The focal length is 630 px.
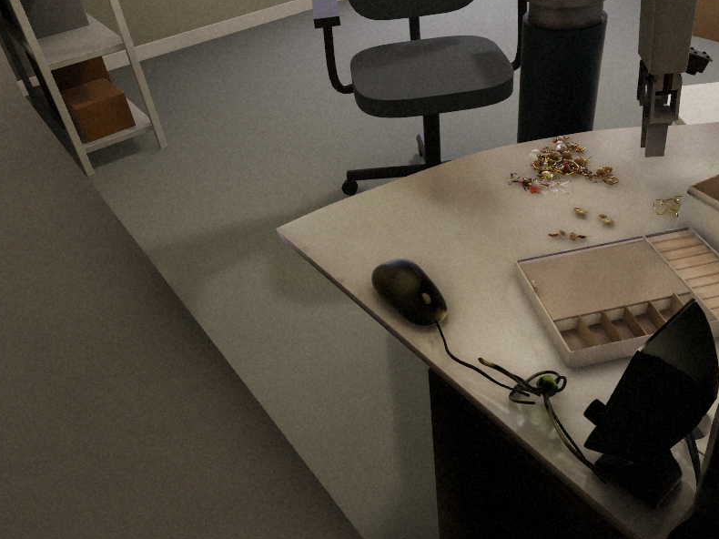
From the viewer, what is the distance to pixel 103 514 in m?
1.408

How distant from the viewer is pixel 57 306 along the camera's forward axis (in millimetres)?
2007

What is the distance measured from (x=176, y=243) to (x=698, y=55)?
1793 mm

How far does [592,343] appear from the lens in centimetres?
62.2

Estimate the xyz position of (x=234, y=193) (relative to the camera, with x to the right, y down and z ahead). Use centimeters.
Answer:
(-47.2, -28.7, 242.0)

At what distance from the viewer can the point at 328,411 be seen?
5.092 feet

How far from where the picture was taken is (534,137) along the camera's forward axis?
127.7cm

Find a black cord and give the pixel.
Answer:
(543,388)

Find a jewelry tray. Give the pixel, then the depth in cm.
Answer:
(618, 340), 61.9 cm

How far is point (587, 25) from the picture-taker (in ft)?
3.707

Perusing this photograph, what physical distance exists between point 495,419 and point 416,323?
141 mm

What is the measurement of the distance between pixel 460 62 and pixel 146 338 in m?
1.245

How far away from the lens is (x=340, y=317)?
5.949 feet

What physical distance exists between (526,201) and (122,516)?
111.8 centimetres

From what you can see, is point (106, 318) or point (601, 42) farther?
point (106, 318)

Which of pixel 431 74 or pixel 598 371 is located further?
pixel 431 74

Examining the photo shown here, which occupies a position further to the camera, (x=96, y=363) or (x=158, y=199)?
(x=158, y=199)

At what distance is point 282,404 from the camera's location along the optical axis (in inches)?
62.49

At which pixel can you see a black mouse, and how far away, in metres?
(396,274), 0.702 metres

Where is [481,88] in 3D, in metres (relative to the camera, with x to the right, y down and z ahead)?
(0.341, -0.507, 1.773)
